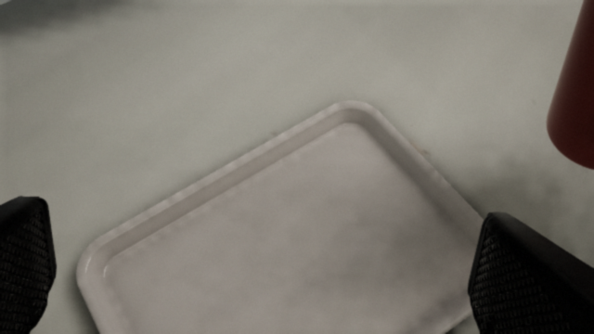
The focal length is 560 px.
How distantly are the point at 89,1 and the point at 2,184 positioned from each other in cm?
21.5

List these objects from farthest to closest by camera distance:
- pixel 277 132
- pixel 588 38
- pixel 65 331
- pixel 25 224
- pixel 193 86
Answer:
pixel 193 86 → pixel 277 132 → pixel 65 331 → pixel 588 38 → pixel 25 224

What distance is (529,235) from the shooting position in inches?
4.28

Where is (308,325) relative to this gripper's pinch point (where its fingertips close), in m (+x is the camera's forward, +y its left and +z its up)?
(0.249, -0.014, -0.089)

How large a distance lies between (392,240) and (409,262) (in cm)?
2.0

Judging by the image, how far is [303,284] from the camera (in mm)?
388

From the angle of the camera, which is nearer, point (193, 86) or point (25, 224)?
point (25, 224)

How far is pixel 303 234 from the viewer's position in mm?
408

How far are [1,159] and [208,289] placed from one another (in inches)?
8.60

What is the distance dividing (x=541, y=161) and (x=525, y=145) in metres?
0.018

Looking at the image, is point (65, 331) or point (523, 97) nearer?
point (65, 331)

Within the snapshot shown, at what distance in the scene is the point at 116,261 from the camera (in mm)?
406

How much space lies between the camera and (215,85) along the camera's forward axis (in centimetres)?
49.4

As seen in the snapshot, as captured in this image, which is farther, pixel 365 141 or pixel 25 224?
pixel 365 141

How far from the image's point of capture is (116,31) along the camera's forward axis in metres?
0.539

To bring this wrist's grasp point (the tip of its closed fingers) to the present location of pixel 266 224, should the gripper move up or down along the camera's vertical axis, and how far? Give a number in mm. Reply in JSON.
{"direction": "down", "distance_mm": 26}

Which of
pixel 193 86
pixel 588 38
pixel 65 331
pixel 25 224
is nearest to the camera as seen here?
pixel 25 224

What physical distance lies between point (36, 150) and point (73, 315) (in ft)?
0.506

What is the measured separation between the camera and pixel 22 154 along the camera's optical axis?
0.466 meters

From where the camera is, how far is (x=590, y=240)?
395mm

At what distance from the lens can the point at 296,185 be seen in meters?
0.431

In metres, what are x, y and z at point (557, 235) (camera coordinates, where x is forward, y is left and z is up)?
(0.399, -0.185, -0.049)

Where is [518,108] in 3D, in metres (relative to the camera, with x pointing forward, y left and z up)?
(0.461, -0.182, 0.048)

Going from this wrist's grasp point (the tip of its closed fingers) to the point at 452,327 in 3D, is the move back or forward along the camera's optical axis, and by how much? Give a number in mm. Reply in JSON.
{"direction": "forward", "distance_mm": 232}

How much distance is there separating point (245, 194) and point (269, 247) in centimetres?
4.9

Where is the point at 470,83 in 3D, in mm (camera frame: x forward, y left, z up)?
(478, -148, 72)

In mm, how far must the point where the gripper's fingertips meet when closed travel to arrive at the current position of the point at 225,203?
307
